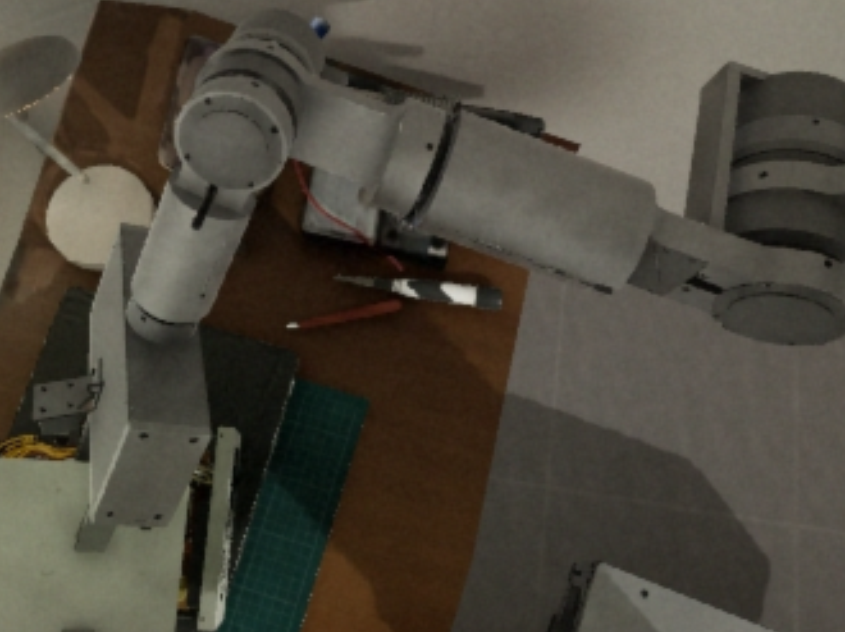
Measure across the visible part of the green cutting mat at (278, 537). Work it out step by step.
Physical span ≈ 7.2 cm
Endpoints: (248, 528), (325, 551)
Span in pixels = √((325 - 248)² + (551 - 528)²) = 80 px
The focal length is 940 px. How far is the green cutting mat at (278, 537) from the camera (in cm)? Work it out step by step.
Distance from the camera = focal length × physical span / span in pixels = 940 × 7.2 / 80 = 84.6 cm
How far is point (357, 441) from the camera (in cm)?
87.4
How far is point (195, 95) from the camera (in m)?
0.458
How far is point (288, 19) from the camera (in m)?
0.537
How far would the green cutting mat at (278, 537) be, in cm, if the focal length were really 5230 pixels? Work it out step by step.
Distance from the camera = focal length × physical span / span in pixels = 5230 × 7.2 / 80 = 470.7 cm
